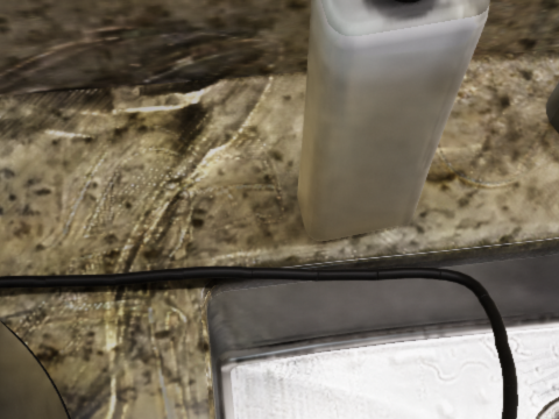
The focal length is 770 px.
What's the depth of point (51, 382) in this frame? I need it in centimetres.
34.1 cm.
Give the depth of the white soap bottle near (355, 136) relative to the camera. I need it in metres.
0.334 m.
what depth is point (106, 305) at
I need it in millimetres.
411 mm.
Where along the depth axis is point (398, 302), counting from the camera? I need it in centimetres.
50.5 cm.
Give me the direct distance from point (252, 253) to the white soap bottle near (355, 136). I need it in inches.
4.6 in.
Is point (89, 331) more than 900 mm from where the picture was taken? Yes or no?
No.
